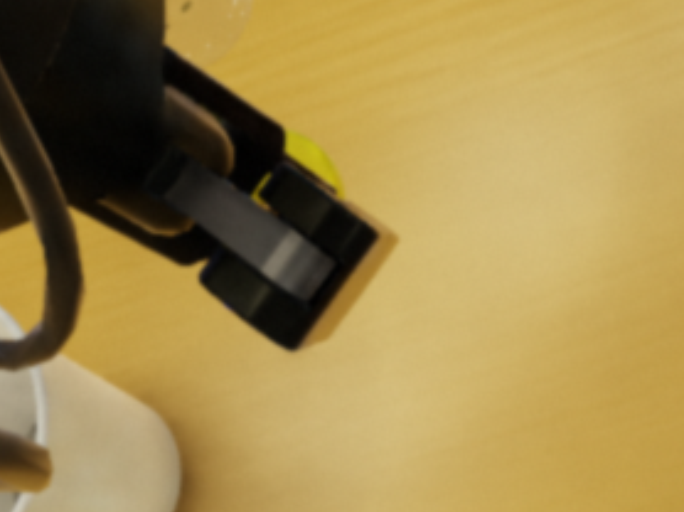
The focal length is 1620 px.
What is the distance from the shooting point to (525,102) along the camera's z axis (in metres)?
0.532

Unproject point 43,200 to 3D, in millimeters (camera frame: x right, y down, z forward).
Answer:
(-33, -6, 185)

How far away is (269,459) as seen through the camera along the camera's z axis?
0.537 m

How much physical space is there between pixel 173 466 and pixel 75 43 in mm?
309

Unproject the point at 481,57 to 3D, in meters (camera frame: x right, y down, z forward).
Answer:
(0.047, -0.066, 0.542)

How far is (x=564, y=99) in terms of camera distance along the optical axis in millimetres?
527

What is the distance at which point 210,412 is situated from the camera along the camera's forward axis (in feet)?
1.801

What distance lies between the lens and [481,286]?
523 millimetres

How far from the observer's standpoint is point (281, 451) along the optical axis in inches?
21.09

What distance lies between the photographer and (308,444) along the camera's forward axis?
0.533 m

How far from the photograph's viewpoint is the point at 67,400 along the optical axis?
469 millimetres

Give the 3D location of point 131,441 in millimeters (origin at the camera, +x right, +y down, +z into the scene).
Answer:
(-66, 58, 510)

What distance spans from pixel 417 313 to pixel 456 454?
0.159 feet

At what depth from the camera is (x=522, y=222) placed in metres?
0.523
